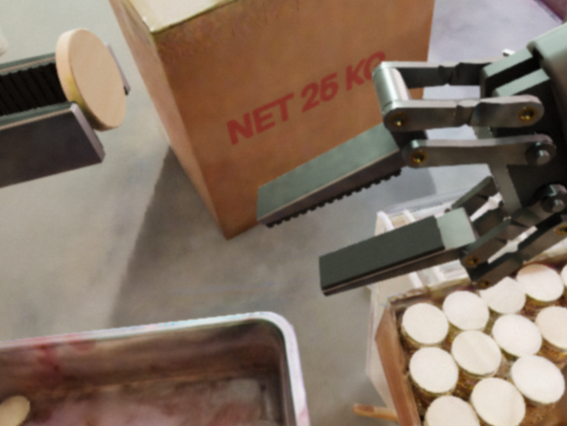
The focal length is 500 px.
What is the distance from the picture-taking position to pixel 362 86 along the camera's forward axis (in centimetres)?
114.4

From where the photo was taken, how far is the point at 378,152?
193mm

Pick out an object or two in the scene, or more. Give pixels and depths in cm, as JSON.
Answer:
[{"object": "wooden disc", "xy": [81, 52], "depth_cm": 16.0}]

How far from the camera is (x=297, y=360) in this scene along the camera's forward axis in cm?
47.3

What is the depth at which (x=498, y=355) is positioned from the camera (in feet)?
1.238

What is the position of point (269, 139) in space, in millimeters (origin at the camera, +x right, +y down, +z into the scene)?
(-32, -165, 1112)

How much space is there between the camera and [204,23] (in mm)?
834

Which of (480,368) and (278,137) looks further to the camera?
(278,137)

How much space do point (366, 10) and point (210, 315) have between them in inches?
29.72

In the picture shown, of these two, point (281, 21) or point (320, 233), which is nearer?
point (281, 21)

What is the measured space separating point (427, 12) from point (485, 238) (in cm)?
100.5

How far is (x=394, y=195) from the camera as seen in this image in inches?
51.94

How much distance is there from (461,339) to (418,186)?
983 millimetres

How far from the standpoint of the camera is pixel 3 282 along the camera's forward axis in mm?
1293

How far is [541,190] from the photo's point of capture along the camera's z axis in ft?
0.656

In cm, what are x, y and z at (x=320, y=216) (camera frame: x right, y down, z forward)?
(9.8, 0.9, 130.6)

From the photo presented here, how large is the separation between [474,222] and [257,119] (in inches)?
32.99

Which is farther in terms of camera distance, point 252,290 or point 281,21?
point 252,290
